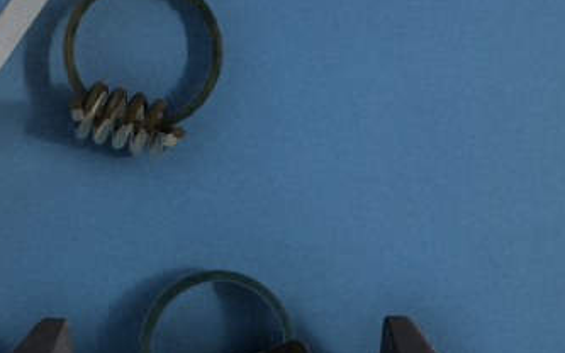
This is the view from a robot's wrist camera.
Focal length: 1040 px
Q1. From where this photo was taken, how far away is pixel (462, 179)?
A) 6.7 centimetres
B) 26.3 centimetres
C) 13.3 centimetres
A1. C

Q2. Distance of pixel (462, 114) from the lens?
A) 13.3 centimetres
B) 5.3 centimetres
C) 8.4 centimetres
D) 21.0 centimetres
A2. A

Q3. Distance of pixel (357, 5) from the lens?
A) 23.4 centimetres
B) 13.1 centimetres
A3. B

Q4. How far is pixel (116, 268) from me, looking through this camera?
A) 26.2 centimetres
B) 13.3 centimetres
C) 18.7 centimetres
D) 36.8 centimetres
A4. B

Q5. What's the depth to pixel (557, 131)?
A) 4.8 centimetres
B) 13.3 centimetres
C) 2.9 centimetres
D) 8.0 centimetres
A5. B

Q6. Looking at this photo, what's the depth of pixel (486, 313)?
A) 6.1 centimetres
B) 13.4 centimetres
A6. B

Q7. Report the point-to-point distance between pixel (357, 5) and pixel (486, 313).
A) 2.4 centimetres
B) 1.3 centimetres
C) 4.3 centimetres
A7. C

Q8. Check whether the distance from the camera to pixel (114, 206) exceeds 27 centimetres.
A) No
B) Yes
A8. A

